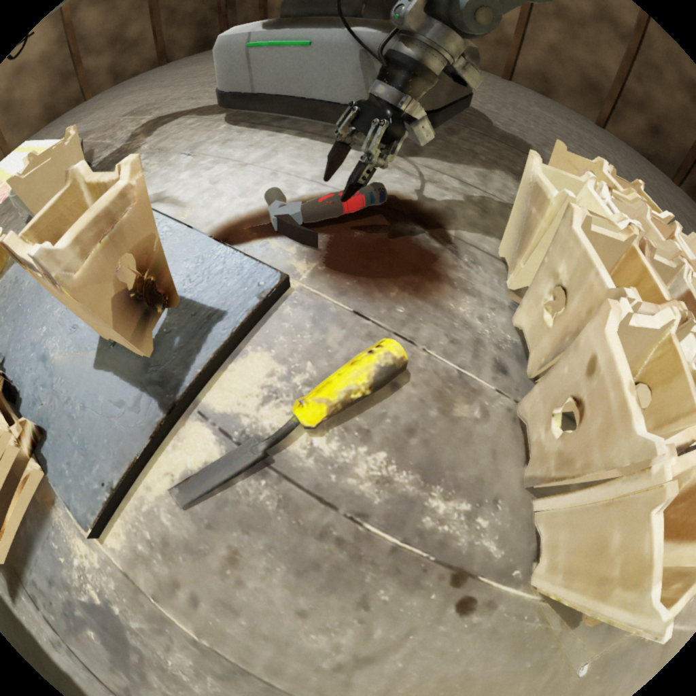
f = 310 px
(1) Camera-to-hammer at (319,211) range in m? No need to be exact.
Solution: Roughly 0.37 m.
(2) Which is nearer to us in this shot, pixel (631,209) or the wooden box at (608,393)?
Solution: The wooden box at (608,393).
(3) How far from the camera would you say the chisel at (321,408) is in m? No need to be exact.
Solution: Roughly 0.25 m.
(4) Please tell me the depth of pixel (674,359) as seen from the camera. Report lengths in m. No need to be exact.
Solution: Roughly 0.15 m.
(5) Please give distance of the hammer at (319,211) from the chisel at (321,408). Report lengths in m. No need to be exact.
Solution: Roughly 0.26 m.
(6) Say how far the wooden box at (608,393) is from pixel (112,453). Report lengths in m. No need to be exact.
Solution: Roughly 0.39 m.
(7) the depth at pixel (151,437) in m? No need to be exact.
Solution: Roughly 0.23 m.
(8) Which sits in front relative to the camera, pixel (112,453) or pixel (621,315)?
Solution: Pixel (621,315).
